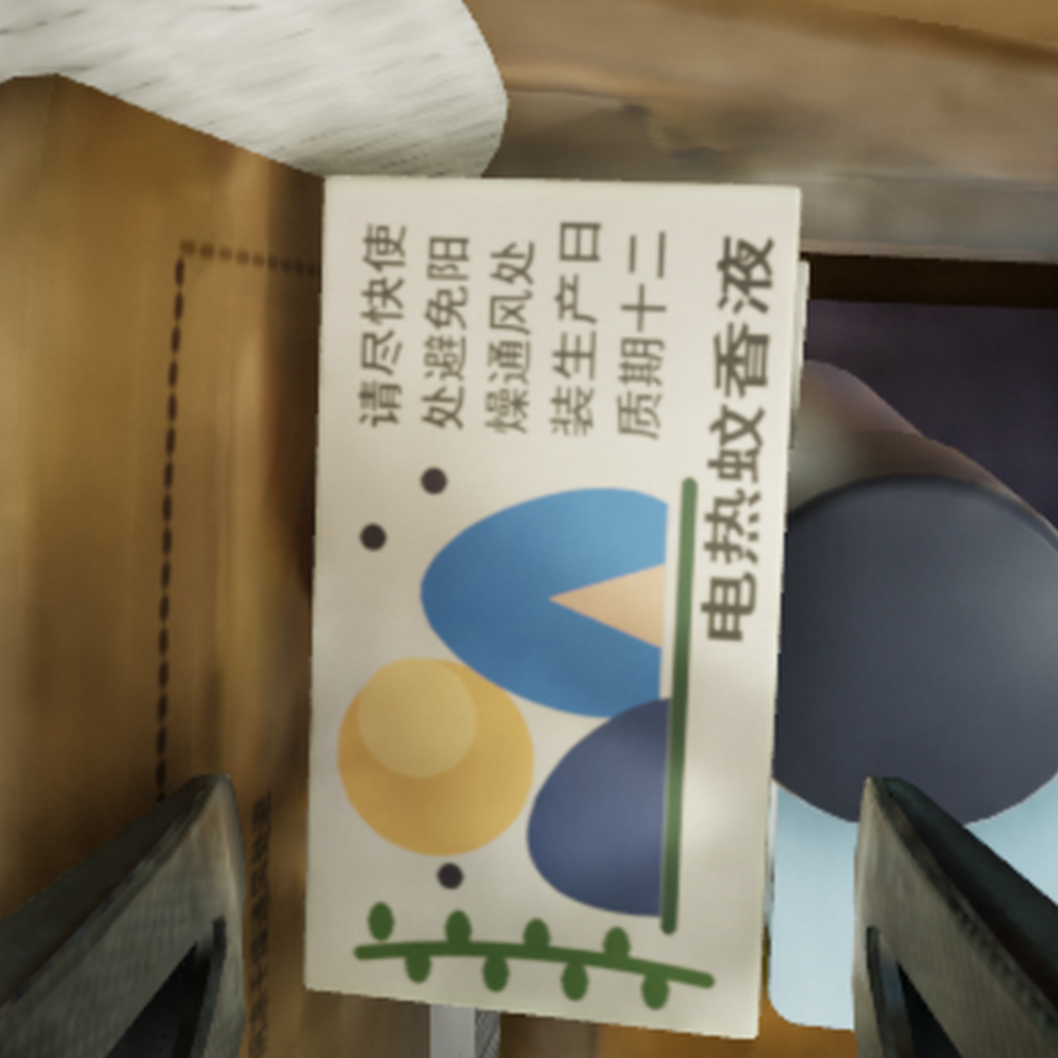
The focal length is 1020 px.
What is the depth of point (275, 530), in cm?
11.7
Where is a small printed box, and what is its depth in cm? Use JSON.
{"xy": [629, 536], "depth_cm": 9.9}
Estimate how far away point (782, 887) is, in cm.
12.9
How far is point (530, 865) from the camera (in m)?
0.102
